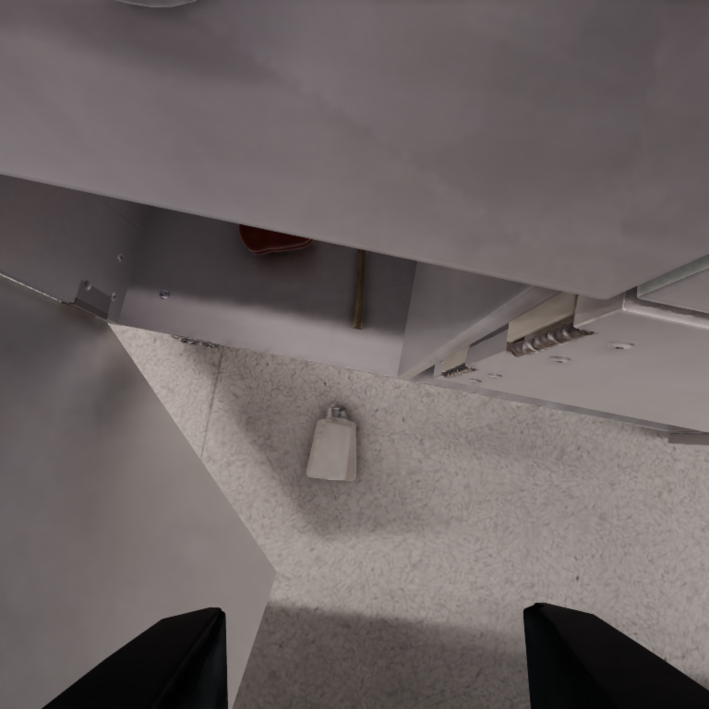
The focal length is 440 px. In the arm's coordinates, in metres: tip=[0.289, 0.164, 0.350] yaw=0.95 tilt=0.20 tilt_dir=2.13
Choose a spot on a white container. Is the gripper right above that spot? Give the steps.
White container: pixel (328, 448)
Spot straight below the gripper: (335, 465)
Gap right in the picture: about -0.007 m
Gap up in the picture: about 0.017 m
Picture right, in the arm's axes = (cos(yaw), sin(yaw)) = (cos(0.95), sin(0.95)) = (0.582, 0.813)
Picture up, in the arm's axes = (-sin(yaw), cos(yaw)) = (-0.813, 0.582)
Move = gap right * picture right + gap up * picture up = -0.007 * (0.582, 0.813) + 0.017 * (-0.813, 0.582) = (-0.018, 0.004) m
Goal = tip + move = (0.289, 0.164) + (-0.018, 0.004) = (0.271, 0.168) m
Length of the move = sqrt((-0.018)^2 + 0.004^2) = 0.018 m
Lined up (within 0.02 m)? 0.018 < 0.02, so yes
